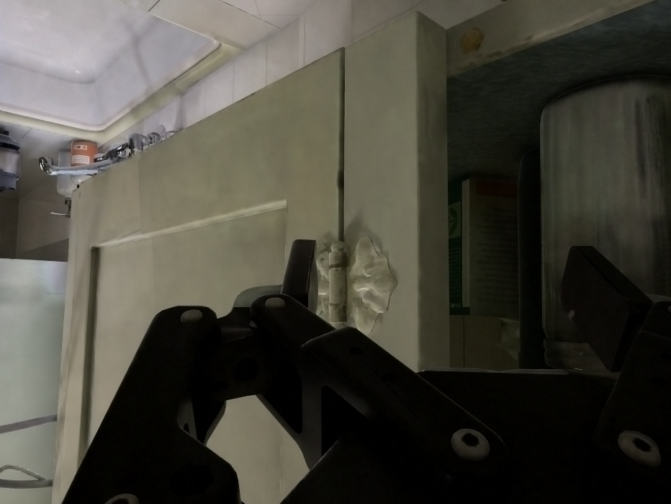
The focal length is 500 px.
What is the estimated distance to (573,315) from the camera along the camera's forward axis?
155 mm

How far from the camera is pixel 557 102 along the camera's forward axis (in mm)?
247

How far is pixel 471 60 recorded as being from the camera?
0.220m

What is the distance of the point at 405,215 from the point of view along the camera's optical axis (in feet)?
0.697

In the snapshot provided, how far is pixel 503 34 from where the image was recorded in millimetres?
210

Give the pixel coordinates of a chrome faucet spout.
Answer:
(46,166)

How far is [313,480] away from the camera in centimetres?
7.6

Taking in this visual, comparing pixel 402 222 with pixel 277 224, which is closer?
pixel 402 222

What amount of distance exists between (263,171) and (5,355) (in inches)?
58.68

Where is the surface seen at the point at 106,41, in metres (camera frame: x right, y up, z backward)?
(-0.556, 0.512, -1.247)

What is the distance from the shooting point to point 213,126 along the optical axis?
339 mm

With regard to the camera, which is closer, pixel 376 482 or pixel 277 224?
pixel 376 482

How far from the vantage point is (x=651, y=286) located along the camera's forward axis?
21.4cm

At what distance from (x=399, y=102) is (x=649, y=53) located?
10.5 centimetres

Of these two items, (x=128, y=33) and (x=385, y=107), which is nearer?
(x=385, y=107)

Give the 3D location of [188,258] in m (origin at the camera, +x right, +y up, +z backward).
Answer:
(-0.105, -0.005, -0.363)

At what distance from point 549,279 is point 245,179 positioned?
0.180 meters

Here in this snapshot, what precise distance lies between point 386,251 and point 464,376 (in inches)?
4.82
